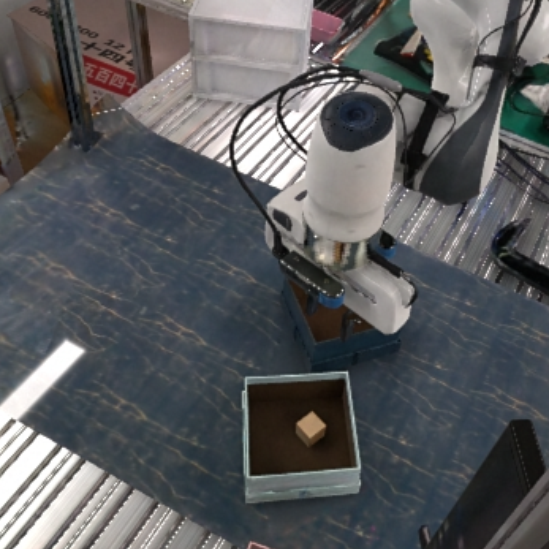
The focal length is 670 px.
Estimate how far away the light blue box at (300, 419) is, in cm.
91.7
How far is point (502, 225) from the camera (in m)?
1.325
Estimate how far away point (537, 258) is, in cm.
126.3
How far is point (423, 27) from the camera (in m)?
1.142
